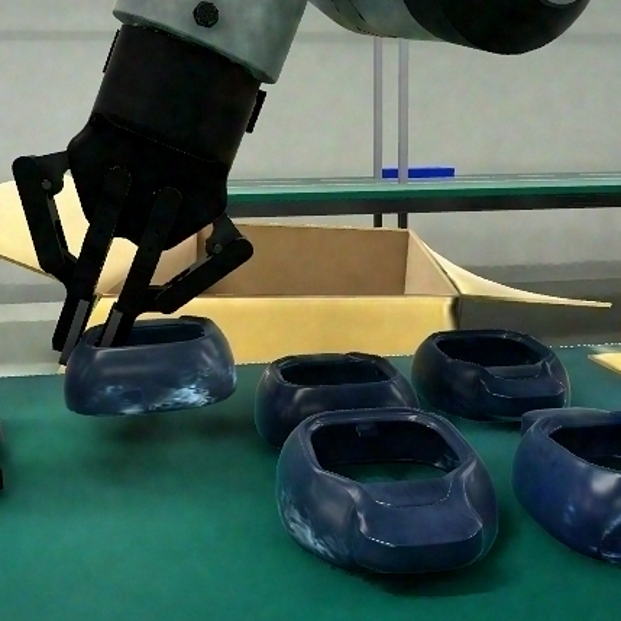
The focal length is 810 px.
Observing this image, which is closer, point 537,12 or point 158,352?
point 537,12

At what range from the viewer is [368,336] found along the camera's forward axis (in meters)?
0.685

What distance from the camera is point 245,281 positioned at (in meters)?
1.179

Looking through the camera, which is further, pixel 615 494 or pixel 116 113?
pixel 116 113

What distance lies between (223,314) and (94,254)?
0.307 m

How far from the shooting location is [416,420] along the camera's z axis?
1.237 feet

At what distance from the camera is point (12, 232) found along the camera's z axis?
2.613 feet

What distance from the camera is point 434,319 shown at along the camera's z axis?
0.698 meters

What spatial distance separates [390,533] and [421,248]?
740 mm

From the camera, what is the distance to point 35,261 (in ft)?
2.452

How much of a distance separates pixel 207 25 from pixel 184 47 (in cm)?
1.6

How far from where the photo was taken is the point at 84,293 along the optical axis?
16.35 inches

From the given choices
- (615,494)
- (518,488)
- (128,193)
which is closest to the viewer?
(615,494)

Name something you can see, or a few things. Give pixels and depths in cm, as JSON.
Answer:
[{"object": "dark blue housing", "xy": [611, 529], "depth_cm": 29.8}]

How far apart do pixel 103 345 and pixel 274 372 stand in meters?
0.093

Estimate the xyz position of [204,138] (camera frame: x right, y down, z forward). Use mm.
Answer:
(-51, -82, 389)

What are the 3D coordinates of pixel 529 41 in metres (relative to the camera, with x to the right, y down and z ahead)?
(0.101, -0.125, 0.375)

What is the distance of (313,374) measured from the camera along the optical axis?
20.12 inches
